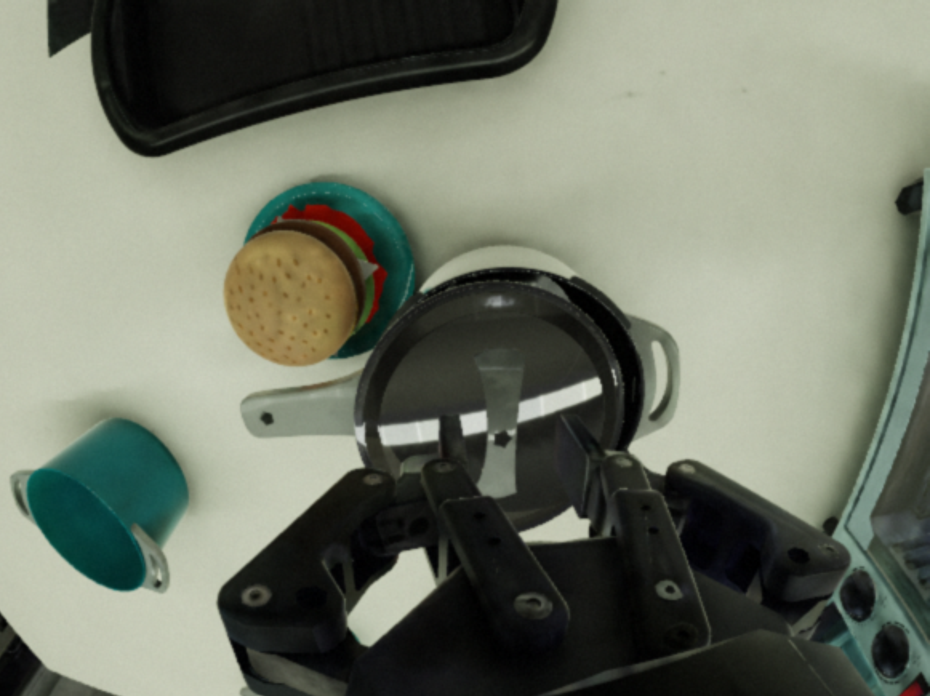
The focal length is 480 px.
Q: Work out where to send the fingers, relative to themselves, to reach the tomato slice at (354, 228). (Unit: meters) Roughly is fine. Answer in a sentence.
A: I can touch the tomato slice at (354, 228) with my fingertips by moving 0.06m to the left, 0.07m up and 0.08m forward.
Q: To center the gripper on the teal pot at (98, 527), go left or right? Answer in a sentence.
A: The side of the gripper that the teal pot at (98, 527) is on is the left.
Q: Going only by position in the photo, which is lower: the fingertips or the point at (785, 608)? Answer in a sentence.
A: In the photo, the point at (785, 608) appears lower than the fingertips.
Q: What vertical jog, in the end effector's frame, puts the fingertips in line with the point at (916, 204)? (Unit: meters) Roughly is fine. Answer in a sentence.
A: For the arm to point straight at the point at (916, 204), its up/down shift in the end effector's frame is 0.13m up.
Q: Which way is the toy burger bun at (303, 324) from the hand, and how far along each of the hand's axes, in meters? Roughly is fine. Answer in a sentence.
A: Measured from the fingertips in the gripper frame, the toy burger bun at (303, 324) lies 0.08m to the left, 0.03m up and 0.04m forward.
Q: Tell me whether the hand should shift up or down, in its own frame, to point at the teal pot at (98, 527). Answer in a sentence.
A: For pointing at the teal pot at (98, 527), the required vertical shift in the tool frame is down.
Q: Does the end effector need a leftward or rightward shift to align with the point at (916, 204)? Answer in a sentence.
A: In the photo, the point at (916, 204) is found to the right of the gripper.
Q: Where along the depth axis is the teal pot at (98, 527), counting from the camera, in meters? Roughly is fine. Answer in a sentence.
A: The teal pot at (98, 527) is at a depth of 0.34m.
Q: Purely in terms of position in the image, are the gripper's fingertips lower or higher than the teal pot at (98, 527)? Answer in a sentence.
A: In the image, the gripper's fingertips appear higher than the teal pot at (98, 527).
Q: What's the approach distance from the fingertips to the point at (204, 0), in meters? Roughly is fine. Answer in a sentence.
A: Depth-wise, along the approach, the point at (204, 0) lies in front of the fingers by 0.10m.
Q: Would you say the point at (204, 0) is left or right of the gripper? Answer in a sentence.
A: From the hand's current position, the point at (204, 0) is to the left.
